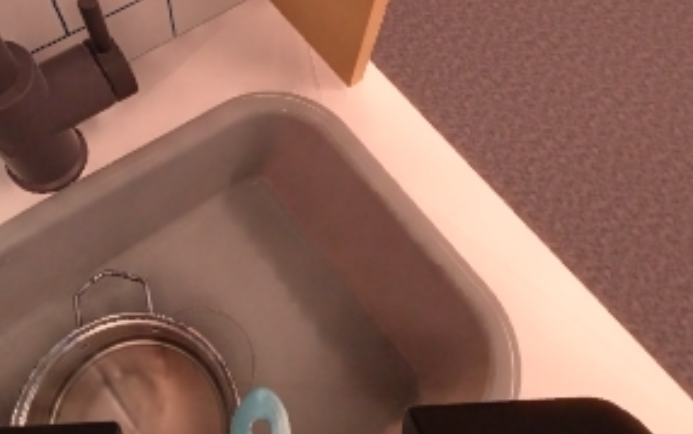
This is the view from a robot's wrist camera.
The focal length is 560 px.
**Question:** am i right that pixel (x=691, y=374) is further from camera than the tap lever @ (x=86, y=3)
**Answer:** Yes

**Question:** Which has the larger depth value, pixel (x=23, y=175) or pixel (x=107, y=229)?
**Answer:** Pixel (x=107, y=229)

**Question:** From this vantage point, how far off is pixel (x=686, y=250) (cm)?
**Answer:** Roughly 103.1cm

